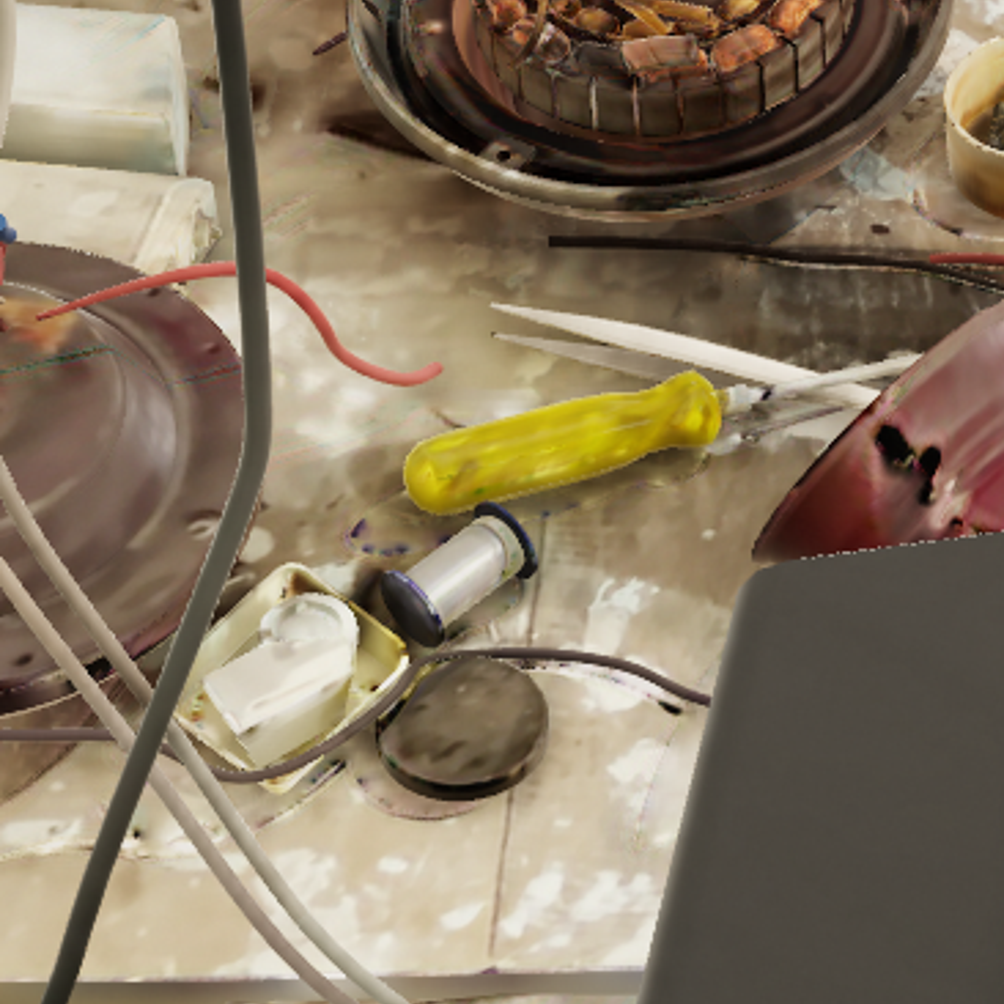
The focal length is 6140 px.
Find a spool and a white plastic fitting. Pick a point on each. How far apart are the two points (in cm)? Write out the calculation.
Spool: at (492, 547), depth ≈ 187.8 cm
White plastic fitting: at (303, 659), depth ≈ 184.7 cm
Difference in the image plane ≈ 6.5 cm
Depth difference = 187.8 - 184.7 = 3.1 cm
Straight-line distance = √(difference in the image plane² + depth difference²) = √(6.5² + 3.1²) = 7.2 cm
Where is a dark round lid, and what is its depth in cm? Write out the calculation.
Pixel: (500, 731)
Edge pixels: (376, 728), (551, 728)
Size in pixels = 551 - 376 = 175 px
Real size ≈ 5.3 cm
Depth = focal length · real size / size in pixels = 6140 · 5.3 / 175 = 186.0 cm
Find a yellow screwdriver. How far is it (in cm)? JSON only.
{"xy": [558, 456], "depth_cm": 190.8}
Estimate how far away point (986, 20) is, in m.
2.056
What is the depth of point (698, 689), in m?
1.867
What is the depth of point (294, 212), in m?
2.011
